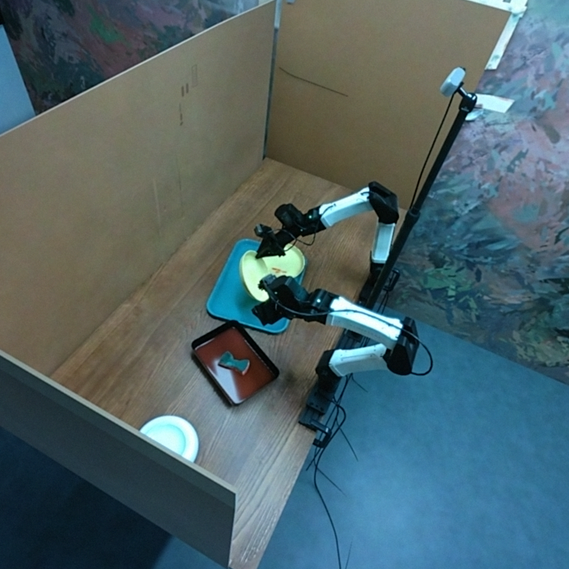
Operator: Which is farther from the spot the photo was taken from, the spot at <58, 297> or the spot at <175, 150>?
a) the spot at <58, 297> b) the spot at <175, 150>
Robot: b
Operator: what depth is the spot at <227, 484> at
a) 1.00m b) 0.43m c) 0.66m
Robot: b
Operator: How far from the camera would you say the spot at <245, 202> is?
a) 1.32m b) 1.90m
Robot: b
